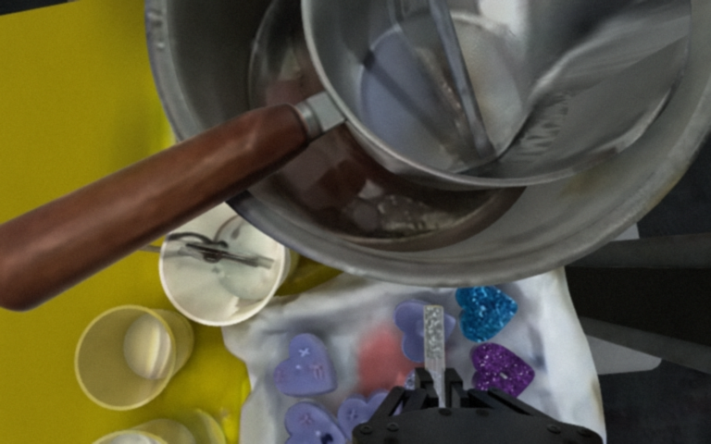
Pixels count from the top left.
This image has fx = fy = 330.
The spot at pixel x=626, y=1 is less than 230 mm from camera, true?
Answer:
Yes
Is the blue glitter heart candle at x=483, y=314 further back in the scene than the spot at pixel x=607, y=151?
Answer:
Yes
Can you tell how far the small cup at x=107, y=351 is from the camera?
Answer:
202 mm
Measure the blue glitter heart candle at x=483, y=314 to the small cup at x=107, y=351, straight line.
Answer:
231 mm
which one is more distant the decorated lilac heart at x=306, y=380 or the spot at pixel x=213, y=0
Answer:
The decorated lilac heart at x=306, y=380
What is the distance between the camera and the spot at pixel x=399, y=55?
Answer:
150 mm
